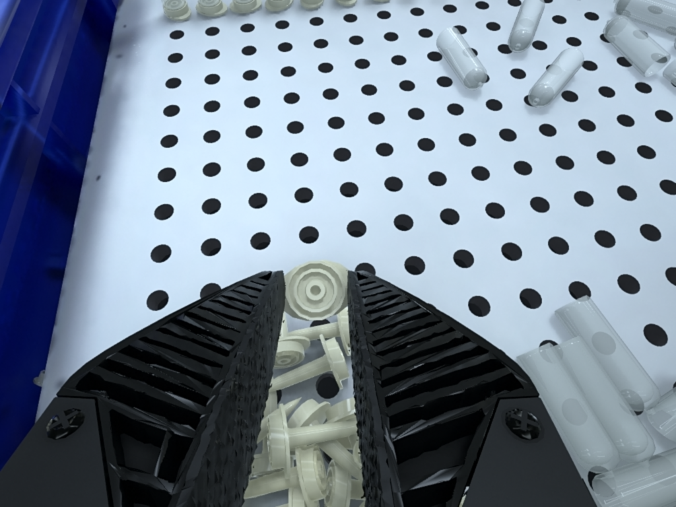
From where this photo was taken, how far away is the clear tube at (x=591, y=457)? Tell me briefly. Answer: Maybe 13.1 cm.
Taking depth into account, what's the distance between the clear tube at (x=591, y=457) and the surface at (x=176, y=87)? Tell me briefly. Answer: About 29.1 cm, straight-line.
Distance from the surface at (x=356, y=155) to the surface at (x=111, y=67)? Answer in a sentence. Answer: That's roughly 17.6 cm.
Work out how far the surface at (x=111, y=67) is from the camera's viewpoint. Answer in a sentence. Answer: The surface at (x=111, y=67) sits about 24.1 cm away.
In this picture, how far from the camera is the surface at (x=356, y=155)? Tell me briefly. Answer: Close to 20.7 cm.
Depth to the surface at (x=241, y=123), please. Tell me briefly. Answer: Estimated at 21.9 cm.
Determine whether the surface at (x=176, y=87) or the surface at (x=354, y=386) is closer to the camera. Tell me briefly. Answer: the surface at (x=354, y=386)
